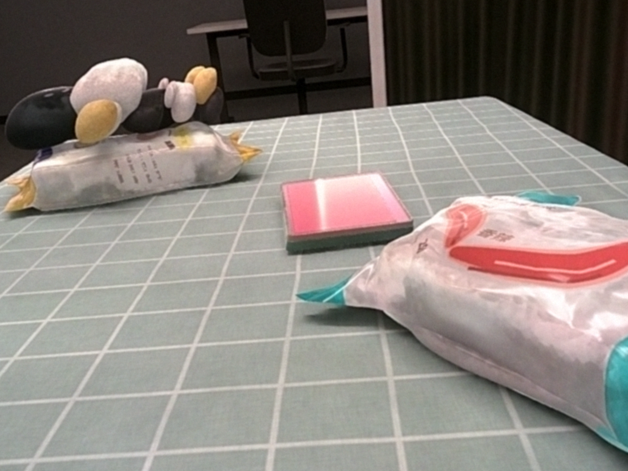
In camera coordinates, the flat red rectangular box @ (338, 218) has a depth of 0.412m.
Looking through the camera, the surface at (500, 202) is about 0.307m away.
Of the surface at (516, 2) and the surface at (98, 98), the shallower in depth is the surface at (98, 98).
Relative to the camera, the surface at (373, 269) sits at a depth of 0.306m.
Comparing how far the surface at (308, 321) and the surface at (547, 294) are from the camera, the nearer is the surface at (547, 294).
